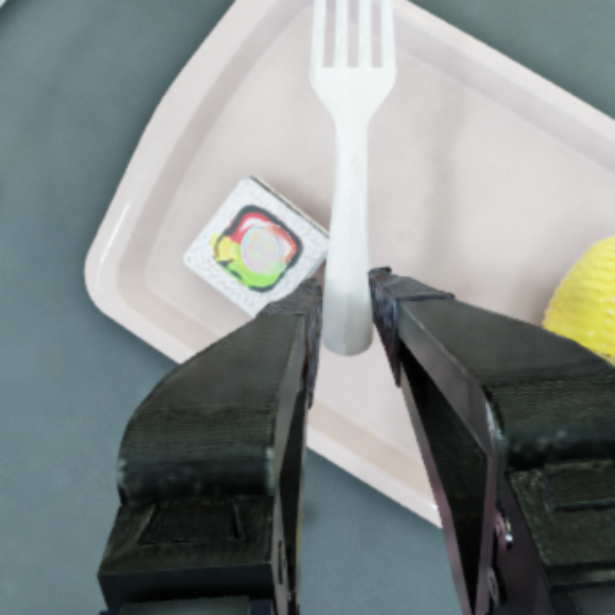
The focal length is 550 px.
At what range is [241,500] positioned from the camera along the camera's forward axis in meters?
0.076

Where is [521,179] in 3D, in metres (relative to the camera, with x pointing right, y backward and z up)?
(0.079, -0.195, 0.049)

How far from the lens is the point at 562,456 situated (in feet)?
0.247

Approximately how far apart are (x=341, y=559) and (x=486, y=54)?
19.1 cm

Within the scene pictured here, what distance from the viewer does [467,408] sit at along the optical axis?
8.5cm

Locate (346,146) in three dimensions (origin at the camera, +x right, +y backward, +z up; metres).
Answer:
(0.010, -0.137, 0.043)

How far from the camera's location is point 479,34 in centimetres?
18.9

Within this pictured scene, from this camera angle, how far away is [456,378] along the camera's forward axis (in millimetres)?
89

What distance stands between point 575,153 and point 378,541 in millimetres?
160

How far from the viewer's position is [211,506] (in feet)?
0.254

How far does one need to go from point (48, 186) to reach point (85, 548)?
13.6cm

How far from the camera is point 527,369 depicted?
0.264 ft

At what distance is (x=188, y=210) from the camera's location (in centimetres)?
20.4
